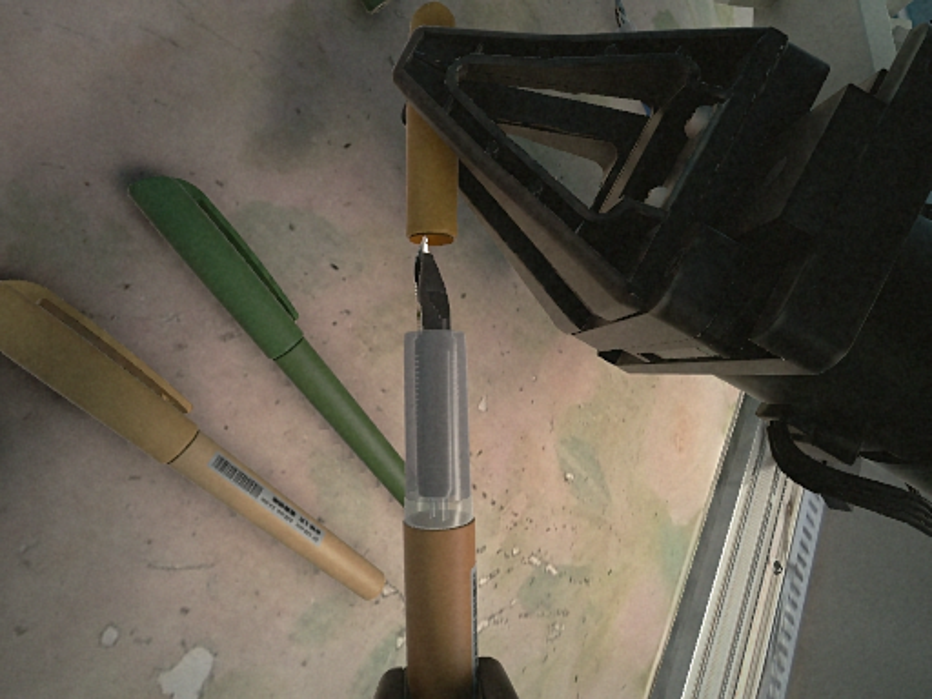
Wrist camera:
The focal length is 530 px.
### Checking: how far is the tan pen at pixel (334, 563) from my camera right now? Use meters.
0.165 meters

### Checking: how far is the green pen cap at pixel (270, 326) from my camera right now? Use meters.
0.154 meters

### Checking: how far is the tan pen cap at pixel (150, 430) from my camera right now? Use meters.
0.134 meters

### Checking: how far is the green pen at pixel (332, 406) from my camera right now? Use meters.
0.167 meters

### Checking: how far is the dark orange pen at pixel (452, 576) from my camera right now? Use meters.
0.081 meters

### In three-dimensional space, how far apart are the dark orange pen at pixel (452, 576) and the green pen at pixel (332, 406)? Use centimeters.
9.6 centimeters

